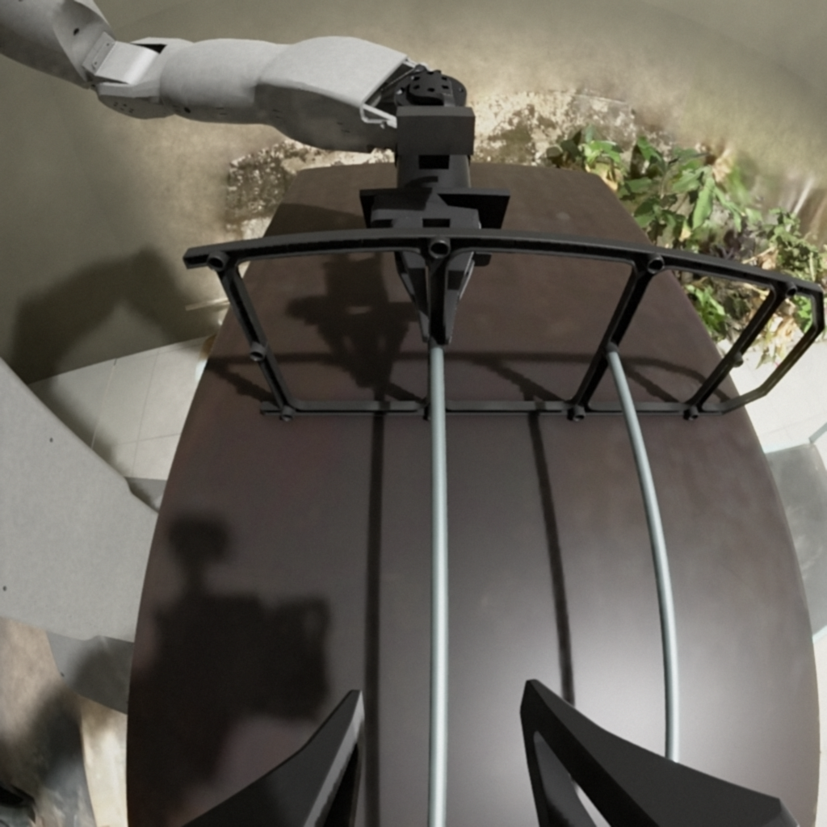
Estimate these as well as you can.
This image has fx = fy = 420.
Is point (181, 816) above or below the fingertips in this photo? below
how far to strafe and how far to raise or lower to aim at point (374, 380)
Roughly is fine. left 2 in; up 3 in
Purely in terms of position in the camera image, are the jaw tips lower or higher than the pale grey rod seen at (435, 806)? higher
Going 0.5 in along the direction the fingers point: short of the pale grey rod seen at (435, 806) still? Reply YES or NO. YES
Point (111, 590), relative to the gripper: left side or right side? left
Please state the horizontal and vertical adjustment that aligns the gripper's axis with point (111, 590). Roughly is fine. left 13 in; down 5 in
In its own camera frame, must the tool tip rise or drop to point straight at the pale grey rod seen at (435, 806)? down
